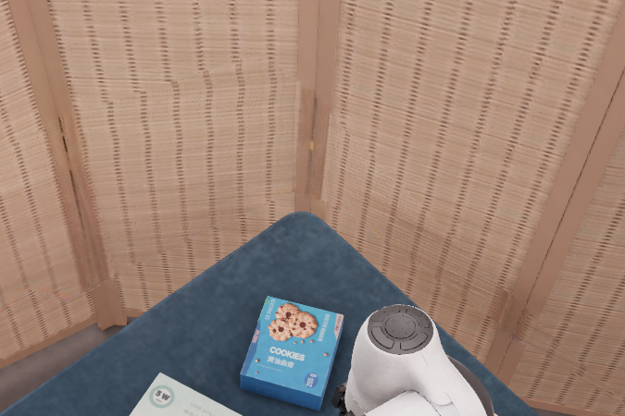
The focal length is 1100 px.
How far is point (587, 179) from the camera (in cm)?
185.5
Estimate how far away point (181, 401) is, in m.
1.738
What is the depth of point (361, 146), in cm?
204.3
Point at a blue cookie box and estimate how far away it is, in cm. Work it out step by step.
Pixel: (283, 359)
Opposite edges: (277, 399), (304, 305)
Size in pixels = √((304 - 277)² + (399 - 305)²) = 98 px
Actual size ≈ 16.9 cm
Depth = focal length × actual size / size in pixels = 1100 × 16.9 / 98 = 189.7 cm
